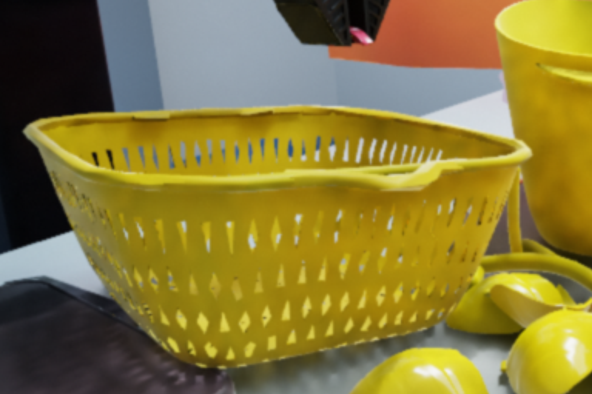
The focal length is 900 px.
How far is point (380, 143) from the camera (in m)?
0.430
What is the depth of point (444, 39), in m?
1.034
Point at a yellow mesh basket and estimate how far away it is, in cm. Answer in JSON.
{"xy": [256, 202], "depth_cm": 26.4}
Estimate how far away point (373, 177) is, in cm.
26.8
